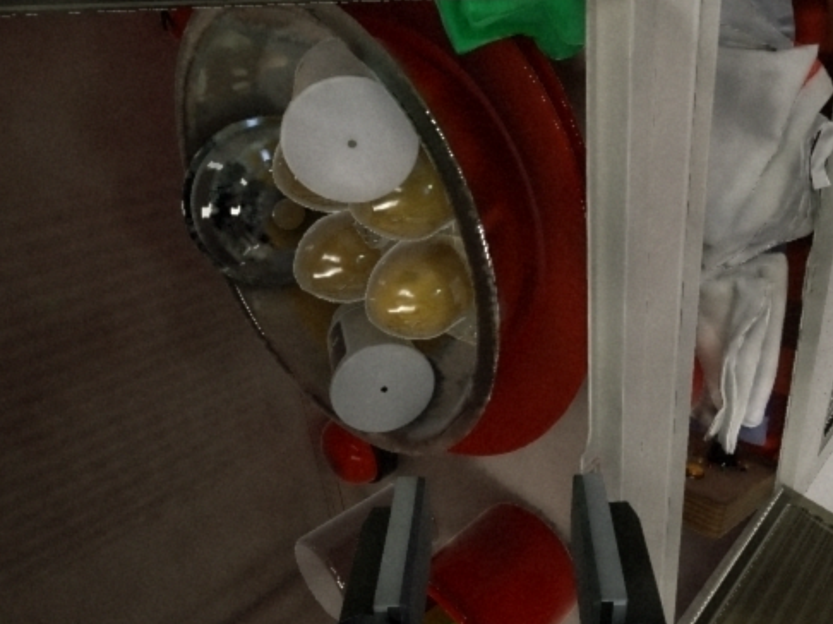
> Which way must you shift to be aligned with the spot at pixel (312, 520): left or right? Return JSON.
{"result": "left"}
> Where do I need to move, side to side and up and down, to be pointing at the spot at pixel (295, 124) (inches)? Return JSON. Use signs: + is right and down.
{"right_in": -2.6, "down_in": -2.7}
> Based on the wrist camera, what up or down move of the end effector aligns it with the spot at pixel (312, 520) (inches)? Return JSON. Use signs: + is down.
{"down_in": 11.2}
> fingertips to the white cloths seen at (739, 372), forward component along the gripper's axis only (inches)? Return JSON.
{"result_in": 11.7}
